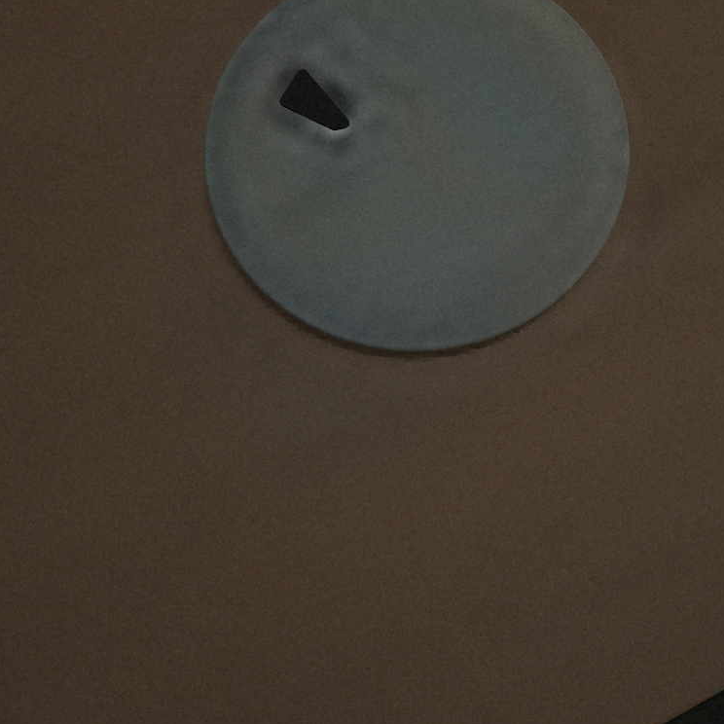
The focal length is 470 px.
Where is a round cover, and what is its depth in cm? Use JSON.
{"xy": [411, 150], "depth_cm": 8.3}
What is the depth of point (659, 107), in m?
0.087
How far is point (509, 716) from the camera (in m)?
0.071
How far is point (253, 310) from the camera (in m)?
0.082
